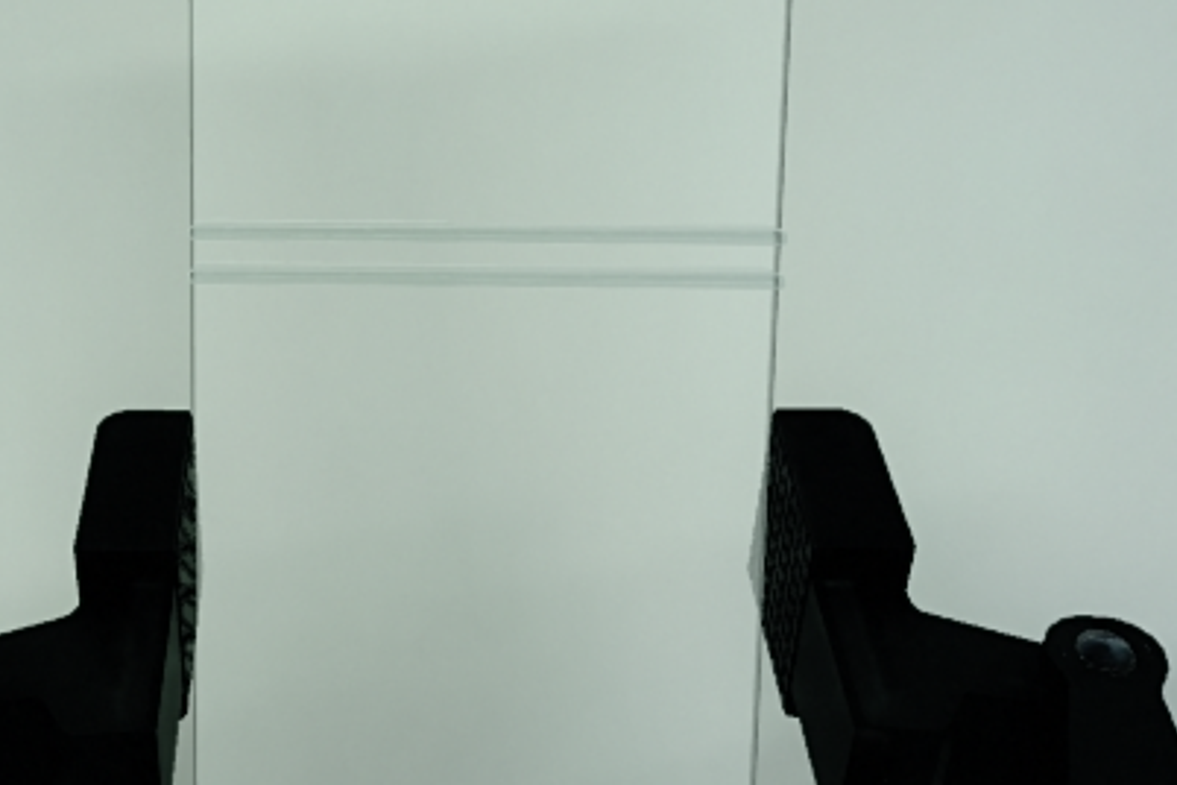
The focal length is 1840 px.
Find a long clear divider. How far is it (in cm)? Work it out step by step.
Location: (478, 493)
Endpoints: (190, 241), (786, 241)
Span in pixels = 786 − 190 = 596 px
True span ≈ 4.9 cm
Depth = focal length × true span ÷ span in pixels = 1840 × 4.9 ÷ 596 = 15.1 cm
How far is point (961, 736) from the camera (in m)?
0.133
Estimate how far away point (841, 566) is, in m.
0.139
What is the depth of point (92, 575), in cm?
14.0
